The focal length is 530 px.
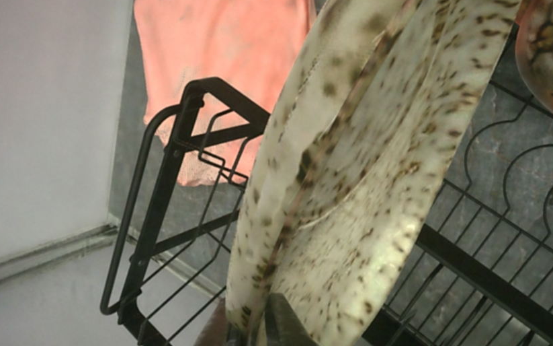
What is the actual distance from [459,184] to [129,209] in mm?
300

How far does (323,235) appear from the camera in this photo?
0.527 feet

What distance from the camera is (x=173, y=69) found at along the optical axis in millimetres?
617

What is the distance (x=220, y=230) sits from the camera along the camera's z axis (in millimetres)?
661

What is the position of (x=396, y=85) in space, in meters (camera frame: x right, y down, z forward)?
(0.031, -0.023, 0.139)

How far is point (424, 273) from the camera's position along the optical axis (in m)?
0.517

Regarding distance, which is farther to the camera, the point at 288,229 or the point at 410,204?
the point at 410,204

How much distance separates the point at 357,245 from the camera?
205 millimetres

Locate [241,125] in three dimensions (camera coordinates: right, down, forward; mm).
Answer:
(-25, -34, 378)

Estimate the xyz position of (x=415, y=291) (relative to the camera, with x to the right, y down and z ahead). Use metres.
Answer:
(0.137, 0.116, 0.526)

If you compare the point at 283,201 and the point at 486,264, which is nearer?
the point at 283,201

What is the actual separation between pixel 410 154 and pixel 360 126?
0.066 metres

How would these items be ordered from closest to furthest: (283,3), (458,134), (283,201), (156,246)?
(283,201) < (458,134) < (156,246) < (283,3)

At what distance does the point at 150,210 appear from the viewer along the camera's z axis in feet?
1.130

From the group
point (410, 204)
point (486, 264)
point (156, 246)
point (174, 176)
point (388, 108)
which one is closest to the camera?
point (388, 108)

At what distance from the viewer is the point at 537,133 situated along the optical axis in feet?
1.422

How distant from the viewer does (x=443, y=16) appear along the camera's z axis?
0.450 feet

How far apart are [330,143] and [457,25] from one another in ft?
0.283

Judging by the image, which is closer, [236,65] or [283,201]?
[283,201]

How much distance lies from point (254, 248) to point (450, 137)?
0.396 ft

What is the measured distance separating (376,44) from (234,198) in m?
0.568

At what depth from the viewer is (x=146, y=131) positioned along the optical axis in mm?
287

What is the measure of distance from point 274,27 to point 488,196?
0.257 m
